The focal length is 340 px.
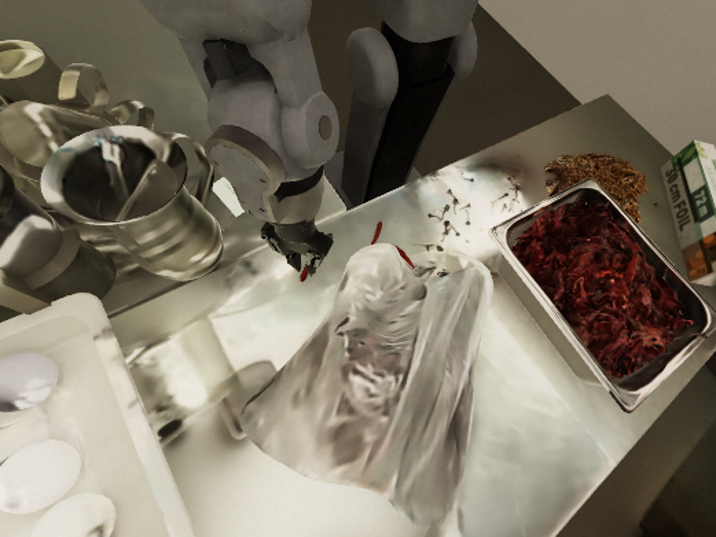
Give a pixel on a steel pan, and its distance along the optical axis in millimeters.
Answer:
(518, 279), 536 millimeters

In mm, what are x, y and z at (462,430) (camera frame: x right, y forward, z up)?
(141, 416, -210)

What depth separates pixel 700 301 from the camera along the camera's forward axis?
476 millimetres

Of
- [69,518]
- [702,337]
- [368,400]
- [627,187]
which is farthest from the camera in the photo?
[627,187]

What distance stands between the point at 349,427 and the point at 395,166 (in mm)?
839

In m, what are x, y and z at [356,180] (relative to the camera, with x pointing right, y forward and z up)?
(0.020, 1.104, 0.275)

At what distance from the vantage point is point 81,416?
50.6 centimetres

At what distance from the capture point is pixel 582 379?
50.4cm

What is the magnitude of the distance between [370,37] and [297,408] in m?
0.653

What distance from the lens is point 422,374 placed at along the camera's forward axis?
1.254 feet

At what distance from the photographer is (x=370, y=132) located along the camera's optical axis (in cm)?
86.8

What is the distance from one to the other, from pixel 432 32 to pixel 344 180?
63.0cm

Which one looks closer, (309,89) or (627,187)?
(309,89)

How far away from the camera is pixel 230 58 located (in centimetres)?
25.2

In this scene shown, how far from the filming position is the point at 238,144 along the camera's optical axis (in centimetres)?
26.4

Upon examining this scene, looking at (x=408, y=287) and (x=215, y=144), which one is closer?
(x=215, y=144)

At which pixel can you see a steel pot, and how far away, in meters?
(114, 192), 0.504 meters

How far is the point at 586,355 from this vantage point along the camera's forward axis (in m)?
0.439

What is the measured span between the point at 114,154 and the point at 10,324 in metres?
0.238
